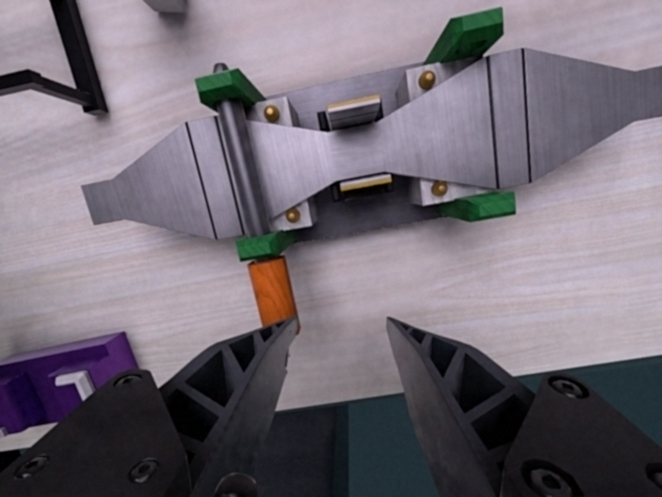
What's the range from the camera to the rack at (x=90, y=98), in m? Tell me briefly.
0.171 meters, roughly.
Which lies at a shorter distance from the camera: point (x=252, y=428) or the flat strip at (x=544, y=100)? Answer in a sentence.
The closer one is point (x=252, y=428).
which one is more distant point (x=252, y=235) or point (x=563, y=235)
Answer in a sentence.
It's point (x=563, y=235).
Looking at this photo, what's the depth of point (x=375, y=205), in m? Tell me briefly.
Close to 0.172 meters.
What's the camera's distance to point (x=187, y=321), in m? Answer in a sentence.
The camera is 0.206 meters from point (x=187, y=321).
